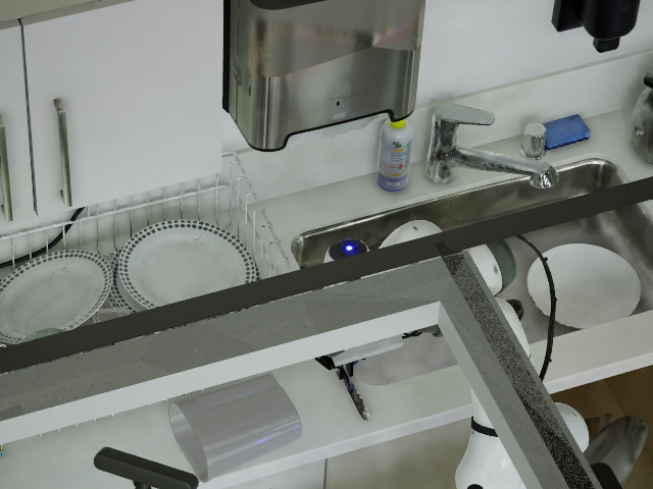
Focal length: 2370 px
How far into the scene is the faucet near (447, 154), counting from the camera? A rough figure will do.
4.8 meters
please estimate depth for the tap lever near (443, 115)
A rough figure will do.
4.7 meters
Estimate the camera's range to the table knife near (348, 384). A rough figure will do.
4.5 meters
Tell me the distance between the camera and the translucent grey container near (230, 422). A rough figure will do.
4.3 meters
The surface at (556, 34) vs the surface at (138, 103), which is nearer the lens?
The surface at (138, 103)
